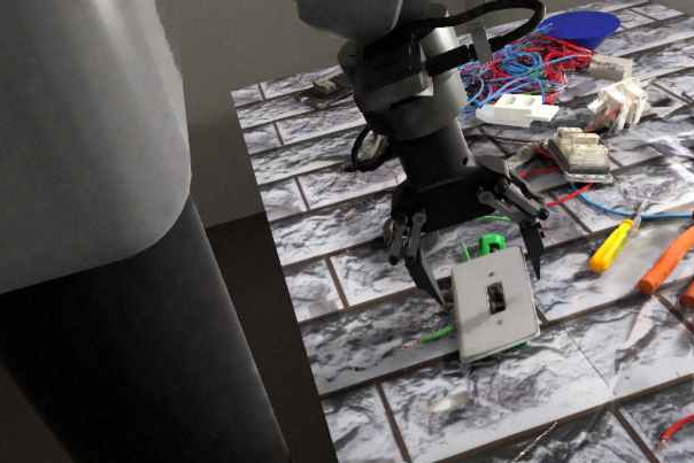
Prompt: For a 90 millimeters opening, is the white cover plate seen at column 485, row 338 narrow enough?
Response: yes

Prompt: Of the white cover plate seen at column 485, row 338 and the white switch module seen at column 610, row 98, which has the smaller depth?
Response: the white cover plate

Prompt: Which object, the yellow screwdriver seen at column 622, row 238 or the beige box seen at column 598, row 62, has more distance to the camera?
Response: the beige box

